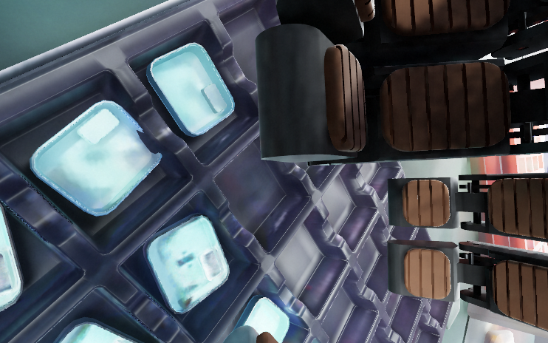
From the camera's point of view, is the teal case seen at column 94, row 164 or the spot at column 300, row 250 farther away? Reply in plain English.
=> Out of the spot at column 300, row 250 and the teal case seen at column 94, row 164, the one further from the camera is the spot at column 300, row 250.
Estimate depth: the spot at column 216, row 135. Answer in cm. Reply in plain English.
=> Relative to the camera, the spot at column 216, row 135 sits at a depth of 18.1 cm.
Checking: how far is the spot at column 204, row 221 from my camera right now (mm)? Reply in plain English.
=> The spot at column 204, row 221 is at a depth of 169 mm.
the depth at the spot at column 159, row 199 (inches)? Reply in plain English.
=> In this image, the depth of the spot at column 159, row 199 is roughly 5.6 in.
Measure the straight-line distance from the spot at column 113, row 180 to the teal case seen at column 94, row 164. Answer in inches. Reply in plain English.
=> distance from the spot at column 113, row 180 to the teal case seen at column 94, row 164 is roughly 0.4 in
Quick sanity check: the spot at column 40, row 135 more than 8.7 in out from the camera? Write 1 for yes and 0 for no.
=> 0
